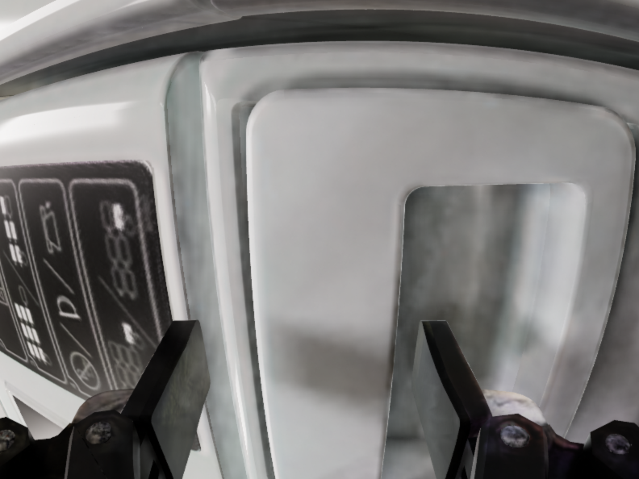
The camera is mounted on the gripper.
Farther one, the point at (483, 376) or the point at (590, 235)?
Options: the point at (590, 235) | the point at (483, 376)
the point at (483, 376)
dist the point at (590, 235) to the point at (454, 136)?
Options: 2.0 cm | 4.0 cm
4.0 cm
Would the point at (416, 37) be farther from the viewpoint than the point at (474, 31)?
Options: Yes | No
Yes
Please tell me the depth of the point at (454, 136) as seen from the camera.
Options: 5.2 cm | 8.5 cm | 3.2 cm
8.5 cm
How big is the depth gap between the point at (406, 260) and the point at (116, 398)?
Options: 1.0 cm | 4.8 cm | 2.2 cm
4.8 cm
